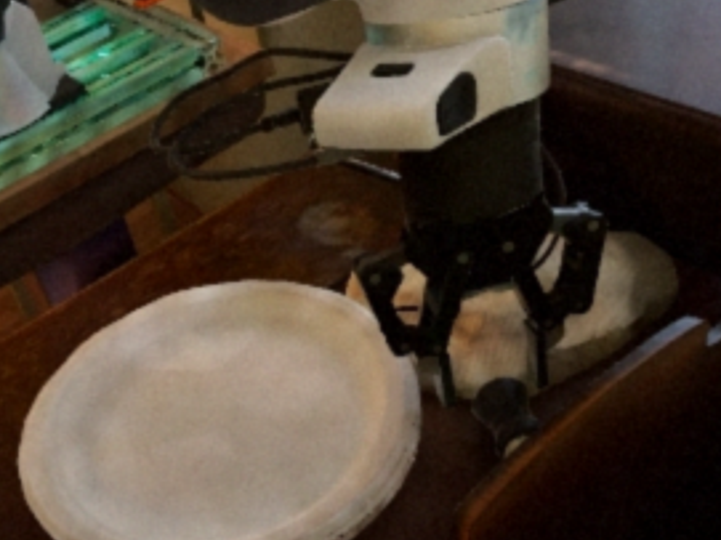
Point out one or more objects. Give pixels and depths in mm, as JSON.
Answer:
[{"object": "white plate", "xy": [299, 405], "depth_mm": 617}]

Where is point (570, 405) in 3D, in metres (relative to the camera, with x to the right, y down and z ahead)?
(0.087, 0.058, 0.406)

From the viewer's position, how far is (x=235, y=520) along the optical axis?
21.61 inches

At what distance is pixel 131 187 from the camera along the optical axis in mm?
1072

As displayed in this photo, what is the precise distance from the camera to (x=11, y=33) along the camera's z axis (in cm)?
94.8

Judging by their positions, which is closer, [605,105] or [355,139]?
[355,139]

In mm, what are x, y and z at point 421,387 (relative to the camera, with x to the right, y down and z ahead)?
(40, 79, 635)

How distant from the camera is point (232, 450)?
593mm

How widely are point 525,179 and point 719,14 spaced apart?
0.321 meters

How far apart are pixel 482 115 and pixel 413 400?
0.652 feet

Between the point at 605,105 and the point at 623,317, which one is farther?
the point at 605,105

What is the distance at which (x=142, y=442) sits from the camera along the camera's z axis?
604 mm

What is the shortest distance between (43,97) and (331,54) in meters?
0.512

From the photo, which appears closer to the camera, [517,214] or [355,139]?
[355,139]

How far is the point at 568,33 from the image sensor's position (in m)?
0.746

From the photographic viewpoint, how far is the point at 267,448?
23.29 inches

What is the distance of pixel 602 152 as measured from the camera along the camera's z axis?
0.716 m

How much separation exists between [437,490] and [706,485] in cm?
17.8
